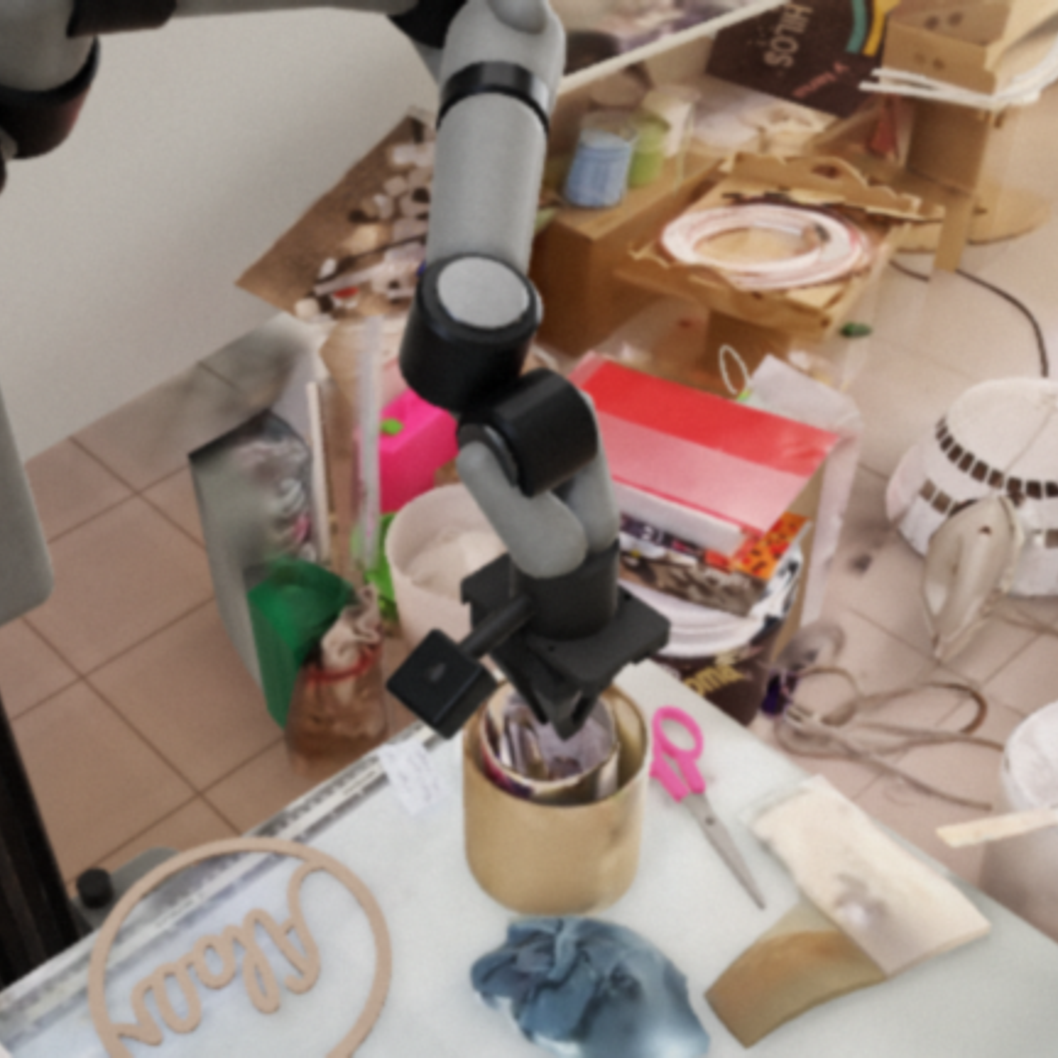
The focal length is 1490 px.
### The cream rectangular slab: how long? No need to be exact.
5 inches

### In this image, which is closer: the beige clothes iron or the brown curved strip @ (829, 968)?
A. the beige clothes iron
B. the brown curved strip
B

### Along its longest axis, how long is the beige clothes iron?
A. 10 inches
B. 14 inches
A

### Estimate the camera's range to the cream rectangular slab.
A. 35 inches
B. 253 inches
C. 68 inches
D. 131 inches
A

